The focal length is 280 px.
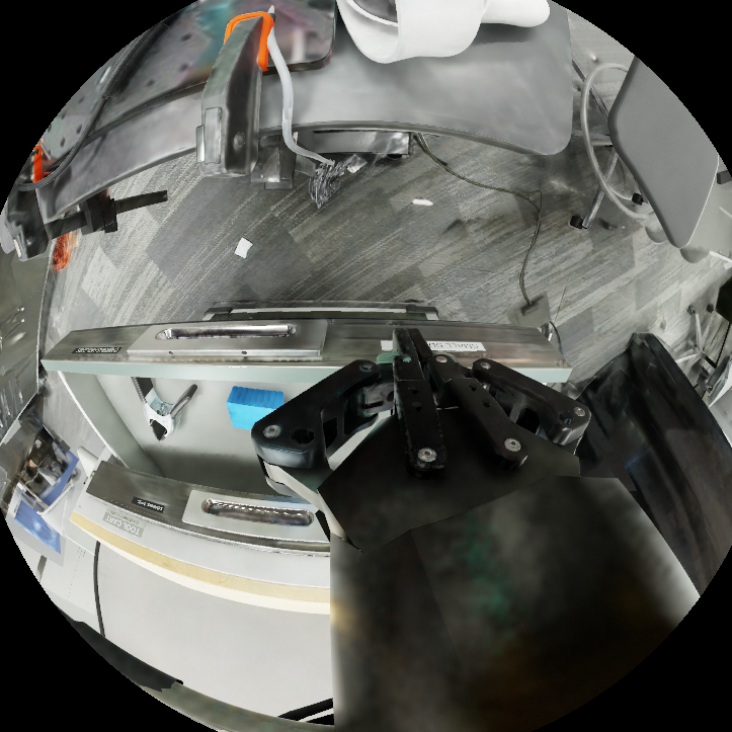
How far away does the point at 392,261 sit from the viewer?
868mm

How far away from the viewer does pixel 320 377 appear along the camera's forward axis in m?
0.204

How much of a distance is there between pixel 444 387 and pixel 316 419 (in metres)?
0.049

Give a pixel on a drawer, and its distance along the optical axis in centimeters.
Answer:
[150,500], 27.7 centimeters

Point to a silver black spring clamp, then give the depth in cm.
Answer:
[171, 425], 31.4 cm

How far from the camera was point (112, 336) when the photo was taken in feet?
0.765

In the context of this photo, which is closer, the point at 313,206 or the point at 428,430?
the point at 428,430

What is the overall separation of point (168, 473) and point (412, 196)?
3.207ft

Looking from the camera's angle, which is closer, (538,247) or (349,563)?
(349,563)

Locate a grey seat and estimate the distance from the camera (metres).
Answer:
[611, 166], 0.467 metres

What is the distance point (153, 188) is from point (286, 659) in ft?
5.119

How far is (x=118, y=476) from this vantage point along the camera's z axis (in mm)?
293

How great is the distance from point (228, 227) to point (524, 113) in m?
0.927

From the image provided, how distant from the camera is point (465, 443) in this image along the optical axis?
7.8cm

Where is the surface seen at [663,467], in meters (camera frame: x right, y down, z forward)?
(1.314, 0.463, 0.650)

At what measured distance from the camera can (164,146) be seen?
0.101 meters

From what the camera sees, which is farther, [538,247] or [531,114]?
[538,247]

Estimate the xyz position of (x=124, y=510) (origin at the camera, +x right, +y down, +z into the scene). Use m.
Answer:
(-0.355, 0.212, 0.255)

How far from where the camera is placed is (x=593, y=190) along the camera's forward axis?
0.645 metres

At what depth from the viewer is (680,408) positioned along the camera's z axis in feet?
2.232
